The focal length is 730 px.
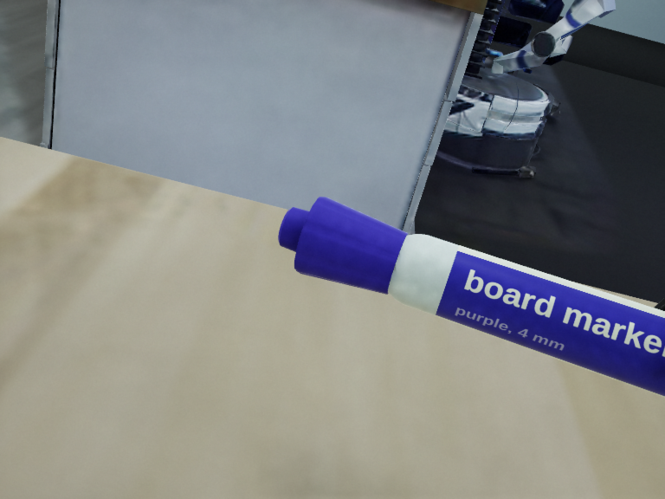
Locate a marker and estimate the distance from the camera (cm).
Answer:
[490, 291], 15.8 cm

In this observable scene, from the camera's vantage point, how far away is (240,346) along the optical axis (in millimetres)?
234

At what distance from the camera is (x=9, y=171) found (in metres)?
0.300

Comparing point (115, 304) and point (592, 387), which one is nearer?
point (115, 304)

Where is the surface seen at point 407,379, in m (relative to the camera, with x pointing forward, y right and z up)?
(0.239, 0.025, -0.043)

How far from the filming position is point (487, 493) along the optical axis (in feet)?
0.662

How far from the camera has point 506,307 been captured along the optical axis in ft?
0.516

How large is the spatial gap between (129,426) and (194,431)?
0.017m

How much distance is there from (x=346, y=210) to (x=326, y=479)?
0.243 feet

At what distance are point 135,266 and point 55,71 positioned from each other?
1.378 metres

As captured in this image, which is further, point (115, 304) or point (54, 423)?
point (115, 304)

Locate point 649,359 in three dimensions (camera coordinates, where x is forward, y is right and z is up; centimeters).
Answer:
(15.2, 6.6, -2.3)

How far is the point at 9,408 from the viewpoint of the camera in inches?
7.39

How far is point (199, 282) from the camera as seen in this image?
0.854ft

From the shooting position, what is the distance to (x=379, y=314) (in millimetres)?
270

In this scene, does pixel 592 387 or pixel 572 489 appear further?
pixel 592 387

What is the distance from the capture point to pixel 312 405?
21.7 cm

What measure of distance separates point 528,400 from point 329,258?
11.6 centimetres
